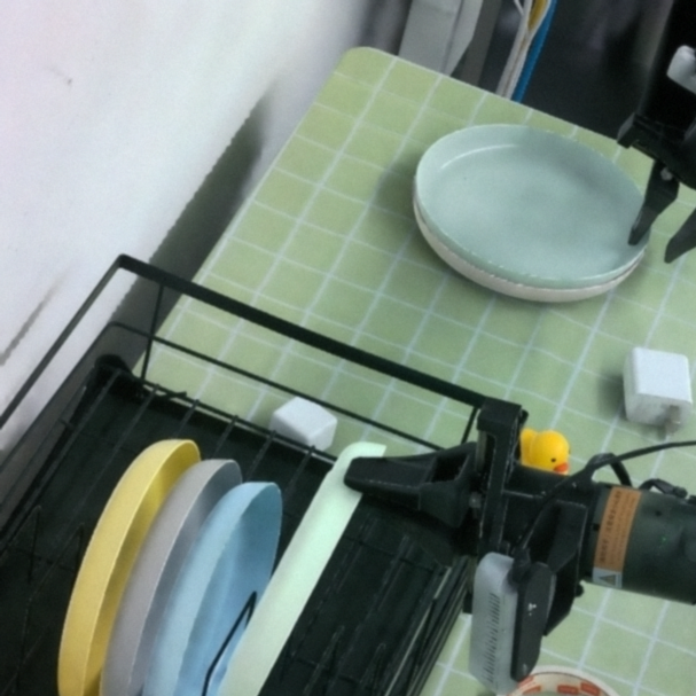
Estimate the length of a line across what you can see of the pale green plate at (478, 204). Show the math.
Physical size ≈ 18.4 cm
Edge pixels: (417, 168), (646, 245)
Size in pixels = √((646 - 417)² + (245 - 168)²) = 242 px
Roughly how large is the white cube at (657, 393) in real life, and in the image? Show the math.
Physical size ≈ 5.8 cm
Edge pixels: (654, 349), (660, 425)
Size in pixels = √((660 - 654)² + (425 - 349)²) = 76 px
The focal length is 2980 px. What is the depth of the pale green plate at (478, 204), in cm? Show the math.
Distance from the camera = focal length × physical size / size in pixels = 2980 × 18.4 / 242 = 226.6 cm
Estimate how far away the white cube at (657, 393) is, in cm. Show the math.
Distance from the camera = focal length × physical size / size in pixels = 2980 × 5.8 / 76 = 227.4 cm
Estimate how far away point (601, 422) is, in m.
2.14
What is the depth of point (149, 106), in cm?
206.3
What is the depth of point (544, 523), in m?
1.61
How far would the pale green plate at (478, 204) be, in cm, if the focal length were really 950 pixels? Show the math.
Distance from the camera = focal length × physical size / size in pixels = 950 × 18.4 / 242 = 72.2 cm
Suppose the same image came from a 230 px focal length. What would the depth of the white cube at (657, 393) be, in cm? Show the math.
Distance from the camera = focal length × physical size / size in pixels = 230 × 5.8 / 76 = 17.6 cm
